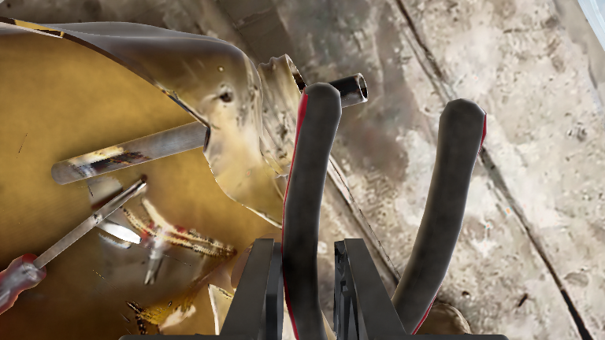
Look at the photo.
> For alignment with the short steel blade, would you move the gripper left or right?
Left.
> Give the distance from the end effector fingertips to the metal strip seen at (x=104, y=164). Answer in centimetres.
15.2 cm.
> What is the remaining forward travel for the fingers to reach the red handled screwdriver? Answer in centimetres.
12.4 cm.
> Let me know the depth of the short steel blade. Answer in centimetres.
32.6 cm.
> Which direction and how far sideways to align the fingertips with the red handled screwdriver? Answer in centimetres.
16.4 cm to the left.
